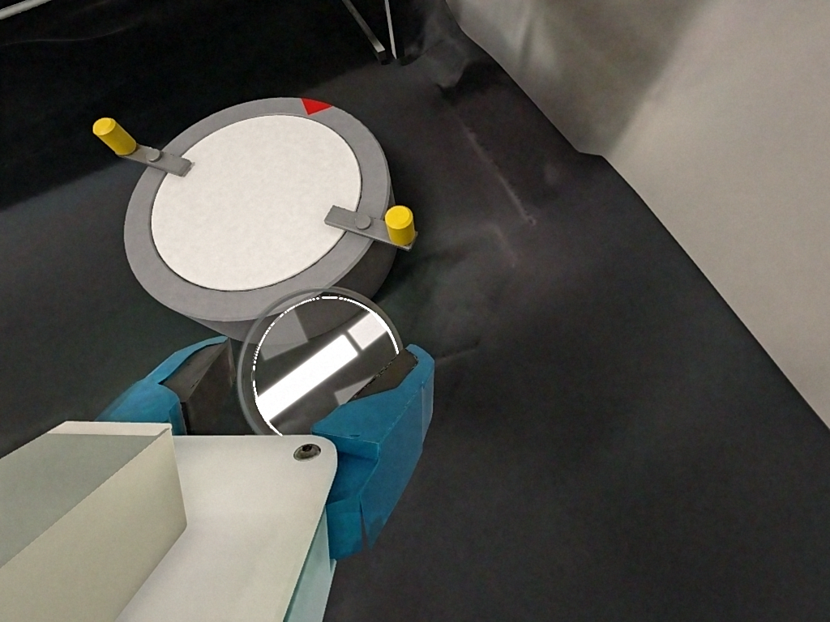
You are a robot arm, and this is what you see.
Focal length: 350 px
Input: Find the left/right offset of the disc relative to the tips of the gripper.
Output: It comes to 80 mm to the left.
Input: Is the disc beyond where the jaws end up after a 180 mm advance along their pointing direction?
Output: No.
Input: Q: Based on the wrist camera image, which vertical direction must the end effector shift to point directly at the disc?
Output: Up, in its own frame.
